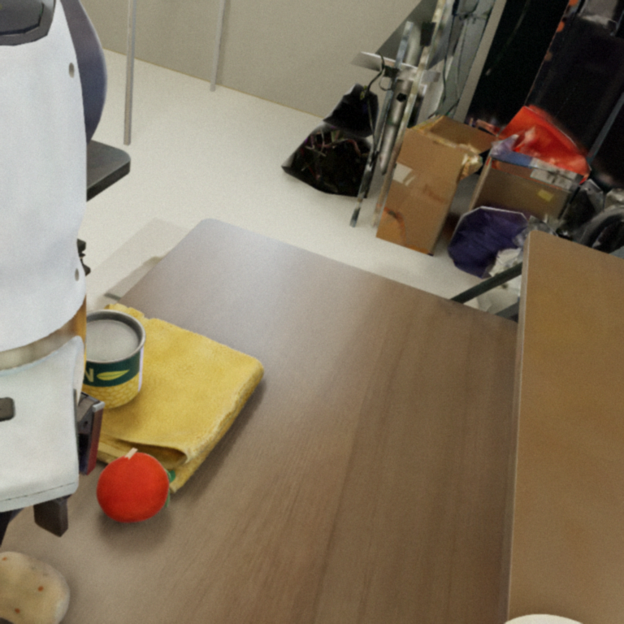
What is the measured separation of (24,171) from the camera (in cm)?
21.6

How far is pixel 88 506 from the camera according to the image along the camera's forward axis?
49.6 centimetres

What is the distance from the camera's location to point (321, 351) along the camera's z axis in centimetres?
70.2

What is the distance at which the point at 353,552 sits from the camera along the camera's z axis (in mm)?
512

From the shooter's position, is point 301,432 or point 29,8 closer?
point 29,8

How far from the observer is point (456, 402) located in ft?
2.234

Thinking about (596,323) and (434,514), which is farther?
(596,323)

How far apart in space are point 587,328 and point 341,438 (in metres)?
0.252

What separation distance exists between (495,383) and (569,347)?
0.156 metres

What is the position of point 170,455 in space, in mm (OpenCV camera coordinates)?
(-116, 117, 529)

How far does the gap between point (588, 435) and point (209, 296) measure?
1.399ft

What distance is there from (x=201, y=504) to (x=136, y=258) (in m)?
1.558

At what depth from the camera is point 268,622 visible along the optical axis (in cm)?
45.3

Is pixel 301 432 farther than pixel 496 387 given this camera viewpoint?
No

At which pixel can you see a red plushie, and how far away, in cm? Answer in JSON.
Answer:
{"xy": [134, 483], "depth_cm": 46.8}

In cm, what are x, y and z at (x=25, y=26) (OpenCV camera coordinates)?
(-9.0, -9.0, 20.3)

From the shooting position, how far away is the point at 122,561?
0.467 meters

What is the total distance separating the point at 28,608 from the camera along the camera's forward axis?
1.311 ft
